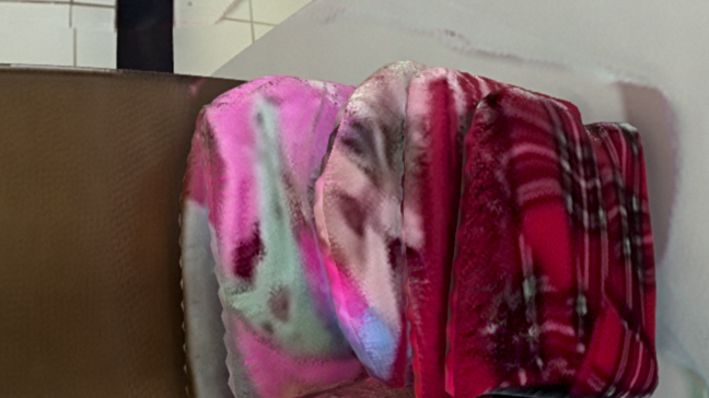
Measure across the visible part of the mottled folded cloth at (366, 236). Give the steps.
Real size ≈ 12.9 cm
Edge pixels: (361, 361), (374, 72)
Size in pixels = sqrt((374 - 361)^2 + (361 - 72)^2) = 289 px
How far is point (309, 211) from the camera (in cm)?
25.9
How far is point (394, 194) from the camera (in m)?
0.234
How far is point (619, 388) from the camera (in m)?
0.255
